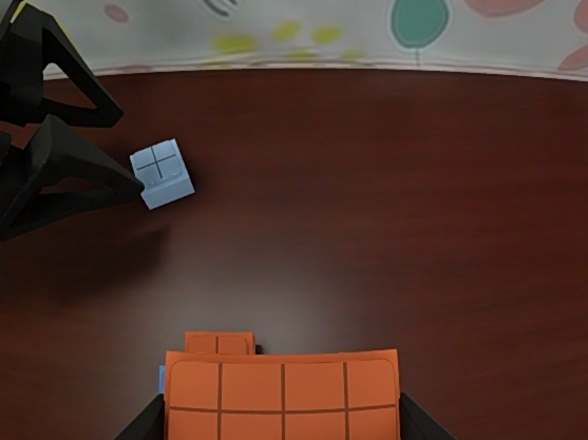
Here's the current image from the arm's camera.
How far is the light blue square brick @ <166, 172> from the end effector fingertips (centimeters)?
about 16.9 cm
